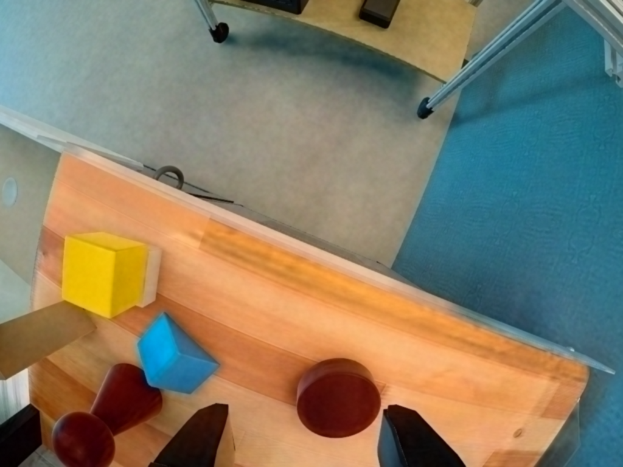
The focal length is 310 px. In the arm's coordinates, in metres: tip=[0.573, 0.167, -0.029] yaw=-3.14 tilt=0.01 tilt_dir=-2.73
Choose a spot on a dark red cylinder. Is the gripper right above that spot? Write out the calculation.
Dark red cylinder: pixel (332, 412)
Spot straight below the gripper: (307, 388)
Offset right in the picture ≈ 0.012 m
Offset up in the picture ≈ -0.014 m
Picture right, in the arm's axes = (cos(yaw), sin(yaw)) = (cos(-3.14), sin(-3.14)) = (-1.000, -0.002)
Picture up, in the arm's axes = (-sin(yaw), cos(yaw)) = (0.002, -1.000)
Move = offset right × picture right + offset up × picture up = 0.012 × (-1.000, -0.002) + (-0.014) × (0.002, -1.000) = (-0.012, 0.014) m
New position = tip + move = (0.573, 0.167) + (-0.012, 0.014) = (0.561, 0.181) m
Length of the move = √((-0.012)² + 0.014²) = 0.018 m
Lined up (within 0.02 m)? 0.018 < 0.02, so yes
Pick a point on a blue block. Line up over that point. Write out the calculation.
Blue block: pixel (168, 343)
Spot straight below the gripper: (307, 388)
Offset right in the picture ≈ -0.066 m
Offset up in the picture ≈ 0.019 m
Picture right, in the arm's axes = (cos(yaw), sin(yaw)) = (cos(-3.14), sin(-3.14)) = (-1.000, -0.002)
Picture up, in the arm's axes = (-sin(yaw), cos(yaw)) = (0.002, -1.000)
Move = offset right × picture right + offset up × picture up = -0.066 × (-1.000, -0.002) + 0.019 × (0.002, -1.000) = (0.066, -0.019) m
New position = tip + move = (0.573, 0.167) + (0.066, -0.019) = (0.639, 0.148) m
Length of the move = √(0.066² + (-0.019)²) = 0.069 m
Lined up before the move (within 0.02 m)? 0.069 ≥ 0.02, so no
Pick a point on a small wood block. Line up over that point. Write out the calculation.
Small wood block: pixel (151, 277)
Spot straight below the gripper: (307, 388)
Offset right in the picture ≈ -0.075 m
Offset up in the picture ≈ 0.050 m
Picture right, in the arm's axes = (cos(yaw), sin(yaw)) = (cos(-3.14), sin(-3.14)) = (-1.000, -0.002)
Picture up, in the arm's axes = (-sin(yaw), cos(yaw)) = (0.002, -1.000)
Move = offset right × picture right + offset up × picture up = -0.075 × (-1.000, -0.002) + 0.050 × (0.002, -1.000) = (0.075, -0.050) m
New position = tip + move = (0.573, 0.167) + (0.075, -0.050) = (0.648, 0.117) m
Length of the move = √(0.075² + (-0.050)²) = 0.090 m
Lined up before the move (within 0.02 m)? 0.090 ≥ 0.02, so no
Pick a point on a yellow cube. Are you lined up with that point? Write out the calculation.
Yellow cube: pixel (101, 284)
Spot straight below the gripper: (307, 388)
Offset right in the picture ≈ -0.080 m
Offset up in the picture ≈ 0.053 m
Picture right, in the arm's axes = (cos(yaw), sin(yaw)) = (cos(-3.14), sin(-3.14)) = (-1.000, -0.002)
Picture up, in the arm's axes = (-sin(yaw), cos(yaw)) = (0.002, -1.000)
Move = offset right × picture right + offset up × picture up = -0.080 × (-1.000, -0.002) + 0.053 × (0.002, -1.000) = (0.080, -0.053) m
New position = tip + move = (0.573, 0.167) + (0.080, -0.053) = (0.653, 0.114) m
Length of the move = √(0.080² + (-0.053)²) = 0.096 m
Lined up (within 0.02 m)? 0.096 ≥ 0.02, so no
